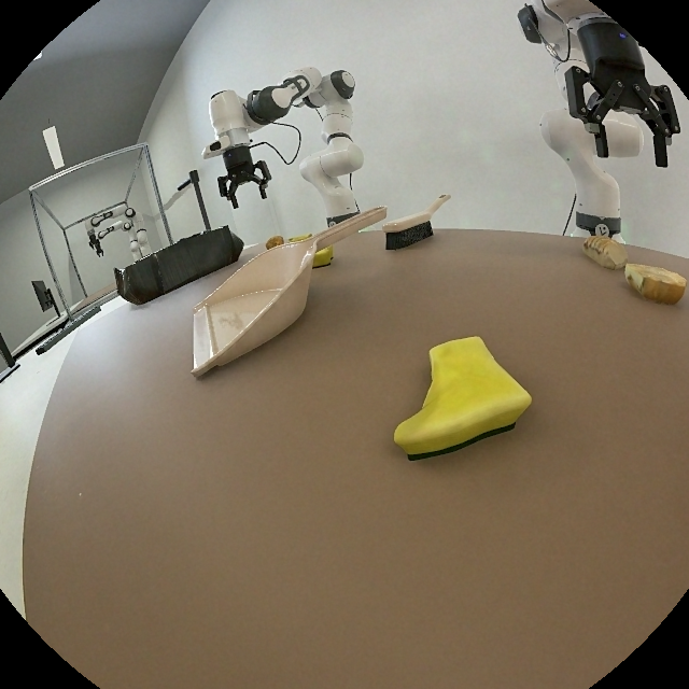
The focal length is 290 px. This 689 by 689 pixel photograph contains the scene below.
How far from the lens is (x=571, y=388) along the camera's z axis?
0.13 metres

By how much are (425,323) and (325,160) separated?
2.776 feet

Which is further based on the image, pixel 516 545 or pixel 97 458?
pixel 97 458

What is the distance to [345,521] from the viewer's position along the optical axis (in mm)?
100

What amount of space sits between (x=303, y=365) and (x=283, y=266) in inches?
8.47

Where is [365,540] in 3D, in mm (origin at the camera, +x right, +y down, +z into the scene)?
(8, 73, 91)

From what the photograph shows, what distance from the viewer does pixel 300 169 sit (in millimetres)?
902

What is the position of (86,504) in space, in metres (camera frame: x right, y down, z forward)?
(-0.164, 0.102, 0.113)

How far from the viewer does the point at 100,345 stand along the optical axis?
16.56 inches

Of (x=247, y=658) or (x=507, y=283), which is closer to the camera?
(x=247, y=658)

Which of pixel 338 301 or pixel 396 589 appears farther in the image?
pixel 338 301

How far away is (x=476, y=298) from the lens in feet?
0.82

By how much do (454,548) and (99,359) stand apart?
509mm

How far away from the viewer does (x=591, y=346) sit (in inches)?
5.95

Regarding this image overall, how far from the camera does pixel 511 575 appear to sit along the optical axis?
0.06m

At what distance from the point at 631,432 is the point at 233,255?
2.897ft

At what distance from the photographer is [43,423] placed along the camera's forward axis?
0.21m

